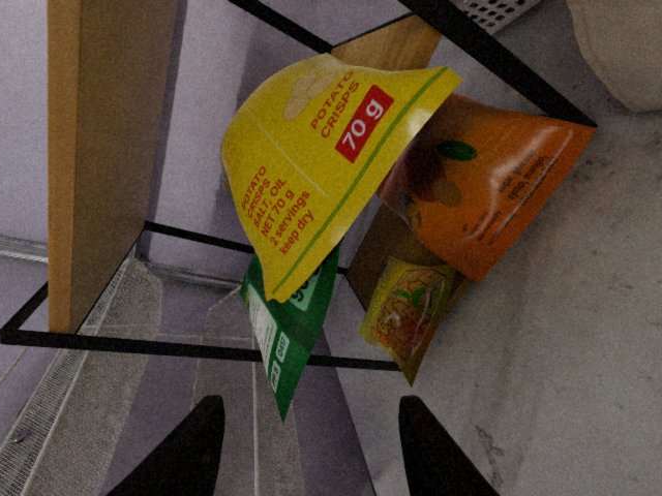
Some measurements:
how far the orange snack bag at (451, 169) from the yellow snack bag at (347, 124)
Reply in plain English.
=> approx 13.1 centimeters
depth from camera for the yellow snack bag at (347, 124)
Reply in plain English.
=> About 15.4 centimeters from the camera.
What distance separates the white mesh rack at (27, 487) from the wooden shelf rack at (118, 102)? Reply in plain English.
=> Around 25.1 centimeters, point to point.
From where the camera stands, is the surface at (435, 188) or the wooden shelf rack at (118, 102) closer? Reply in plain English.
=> That's the wooden shelf rack at (118, 102).
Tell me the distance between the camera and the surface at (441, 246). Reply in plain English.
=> 25.7 centimeters or so.
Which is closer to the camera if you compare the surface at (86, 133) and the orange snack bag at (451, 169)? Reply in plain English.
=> The surface at (86, 133) is in front.
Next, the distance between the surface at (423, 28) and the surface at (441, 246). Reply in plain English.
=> Just about 16.5 centimeters.
